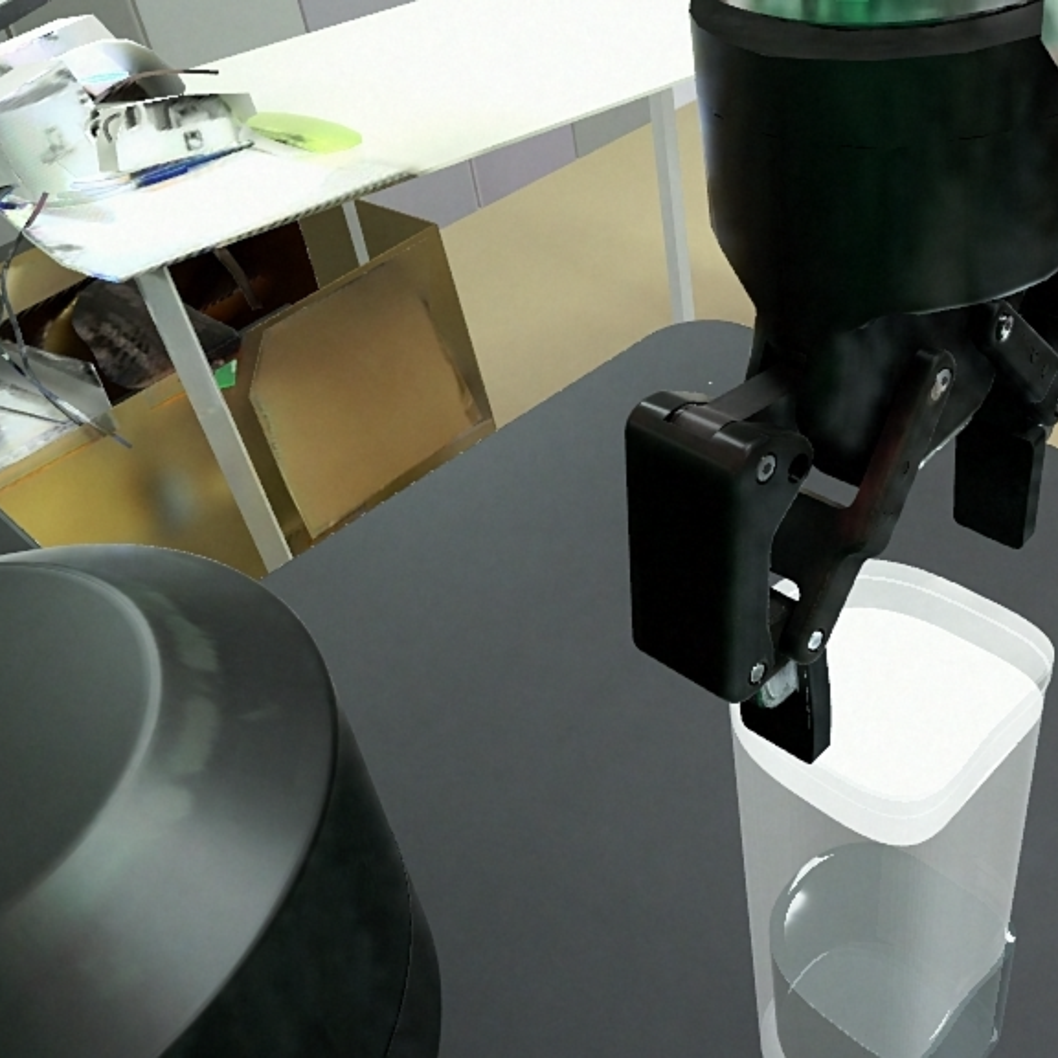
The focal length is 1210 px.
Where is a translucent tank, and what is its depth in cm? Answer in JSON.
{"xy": [875, 983], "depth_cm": 34.7}
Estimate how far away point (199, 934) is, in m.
0.185
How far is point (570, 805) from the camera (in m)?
0.563
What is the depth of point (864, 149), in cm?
19.2
